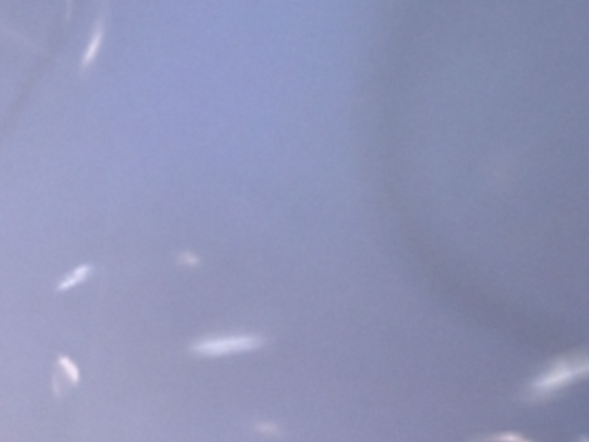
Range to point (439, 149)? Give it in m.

0.088 m

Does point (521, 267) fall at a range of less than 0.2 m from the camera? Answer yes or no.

Yes

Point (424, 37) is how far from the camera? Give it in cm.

8.6 cm

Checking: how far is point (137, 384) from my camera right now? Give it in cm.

13.7 cm

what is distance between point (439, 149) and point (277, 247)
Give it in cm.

2.3 cm

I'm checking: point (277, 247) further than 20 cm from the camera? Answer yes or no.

No

